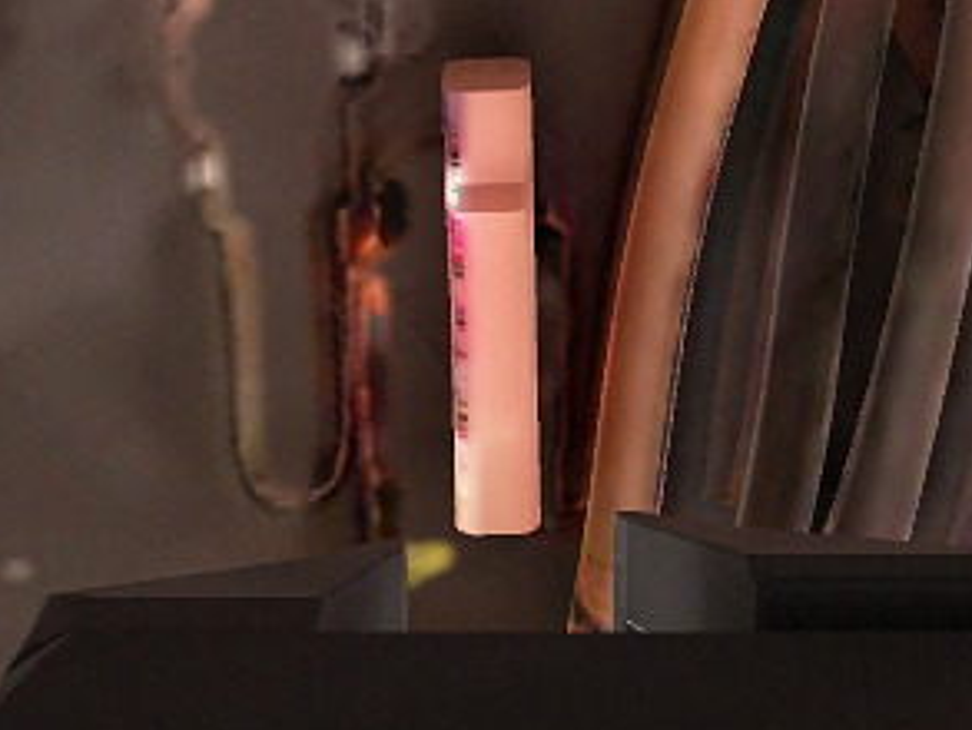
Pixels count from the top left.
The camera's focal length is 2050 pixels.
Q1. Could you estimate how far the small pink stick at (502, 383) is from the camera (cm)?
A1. 24.6 cm

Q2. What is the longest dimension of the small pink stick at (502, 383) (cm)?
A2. 6.0 cm

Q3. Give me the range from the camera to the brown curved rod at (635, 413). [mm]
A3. 257 mm

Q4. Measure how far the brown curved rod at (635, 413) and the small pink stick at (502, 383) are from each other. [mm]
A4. 21 mm

